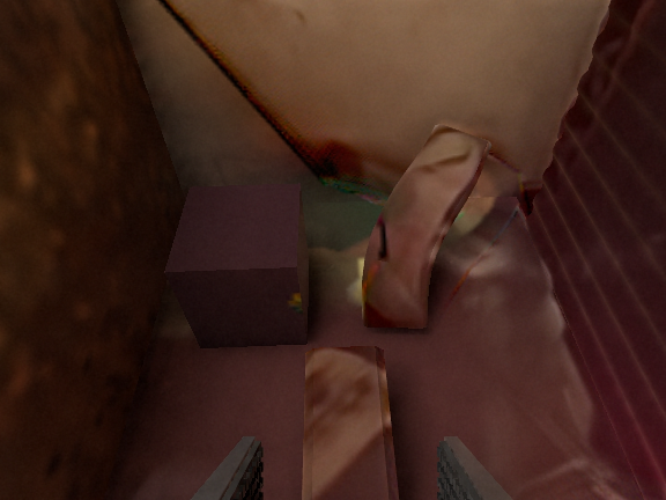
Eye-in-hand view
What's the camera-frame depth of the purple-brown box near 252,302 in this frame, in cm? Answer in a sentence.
It's roughly 22.7 cm from the lens.
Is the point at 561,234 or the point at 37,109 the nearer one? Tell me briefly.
The point at 37,109, I think.
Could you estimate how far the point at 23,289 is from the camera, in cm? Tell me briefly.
Approximately 16.3 cm.
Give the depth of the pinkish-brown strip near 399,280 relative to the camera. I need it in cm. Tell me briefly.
About 24.9 cm from the camera.
